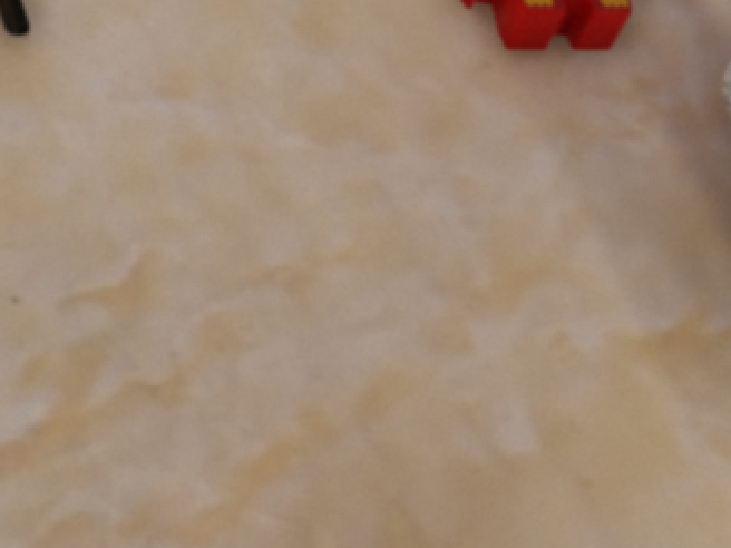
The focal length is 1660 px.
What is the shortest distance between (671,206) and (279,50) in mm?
121

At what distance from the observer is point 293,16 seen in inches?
18.76

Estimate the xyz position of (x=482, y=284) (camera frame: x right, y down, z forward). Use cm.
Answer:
(3.1, 0.3, 44.3)

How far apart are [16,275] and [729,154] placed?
214 millimetres

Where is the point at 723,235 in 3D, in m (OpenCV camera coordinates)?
(0.104, -0.011, 0.475)

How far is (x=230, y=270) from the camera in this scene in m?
0.42

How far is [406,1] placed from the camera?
492 mm

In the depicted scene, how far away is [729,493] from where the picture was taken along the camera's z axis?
42.8cm

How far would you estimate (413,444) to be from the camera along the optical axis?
412mm

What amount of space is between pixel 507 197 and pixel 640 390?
6.7 cm

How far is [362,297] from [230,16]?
95mm

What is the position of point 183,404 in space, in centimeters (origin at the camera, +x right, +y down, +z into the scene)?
(-4.3, 3.1, 40.1)

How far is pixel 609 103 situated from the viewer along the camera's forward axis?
49.1 centimetres

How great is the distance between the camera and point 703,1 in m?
0.53

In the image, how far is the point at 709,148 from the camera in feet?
1.62

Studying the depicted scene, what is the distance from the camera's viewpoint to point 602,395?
1.424 feet
